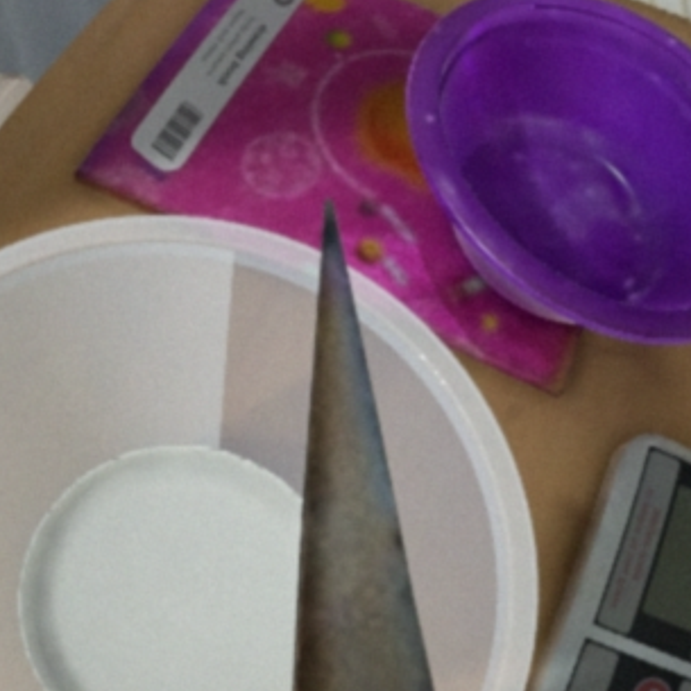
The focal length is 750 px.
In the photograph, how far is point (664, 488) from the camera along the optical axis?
10.51 inches

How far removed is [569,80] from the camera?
0.31 m

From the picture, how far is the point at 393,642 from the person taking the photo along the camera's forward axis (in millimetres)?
75

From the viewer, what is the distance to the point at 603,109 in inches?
12.41

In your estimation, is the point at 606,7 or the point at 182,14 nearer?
the point at 606,7

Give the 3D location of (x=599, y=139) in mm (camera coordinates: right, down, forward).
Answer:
(117, -95, 324)

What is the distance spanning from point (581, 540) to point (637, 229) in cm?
14.1

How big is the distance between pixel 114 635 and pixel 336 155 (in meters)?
0.21

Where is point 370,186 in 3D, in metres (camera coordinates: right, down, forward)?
(0.011, -0.066, 0.307)

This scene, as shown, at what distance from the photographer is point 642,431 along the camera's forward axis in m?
0.29

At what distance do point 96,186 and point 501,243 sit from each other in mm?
167

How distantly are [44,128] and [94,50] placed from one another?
1.99 inches

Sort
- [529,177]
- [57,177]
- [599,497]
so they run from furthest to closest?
[529,177] → [57,177] → [599,497]

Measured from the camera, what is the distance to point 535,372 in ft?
0.94

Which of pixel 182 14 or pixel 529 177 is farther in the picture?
pixel 182 14

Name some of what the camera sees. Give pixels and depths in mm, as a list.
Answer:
- large empty purple bowl (612, 166): 327 mm

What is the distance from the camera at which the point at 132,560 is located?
0.23m

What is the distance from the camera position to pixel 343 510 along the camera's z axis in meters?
0.08
